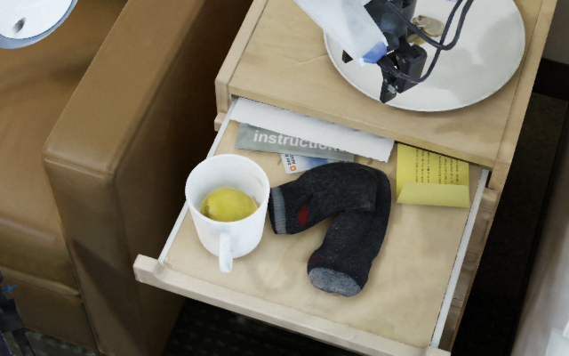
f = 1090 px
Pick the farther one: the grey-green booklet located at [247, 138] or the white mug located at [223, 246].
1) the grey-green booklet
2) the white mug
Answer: 1
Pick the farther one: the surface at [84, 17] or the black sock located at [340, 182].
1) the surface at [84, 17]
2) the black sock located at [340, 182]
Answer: 1
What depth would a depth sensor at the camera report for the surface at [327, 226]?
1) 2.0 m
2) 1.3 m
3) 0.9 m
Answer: 2
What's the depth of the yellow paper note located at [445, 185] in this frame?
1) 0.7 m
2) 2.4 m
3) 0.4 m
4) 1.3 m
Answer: 4
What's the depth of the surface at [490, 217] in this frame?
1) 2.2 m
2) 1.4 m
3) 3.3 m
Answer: 2
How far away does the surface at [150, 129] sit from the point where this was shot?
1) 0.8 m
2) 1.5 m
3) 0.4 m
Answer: 2
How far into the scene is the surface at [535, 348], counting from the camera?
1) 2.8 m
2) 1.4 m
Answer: 2
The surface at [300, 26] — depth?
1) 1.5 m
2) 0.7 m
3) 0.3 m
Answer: 1
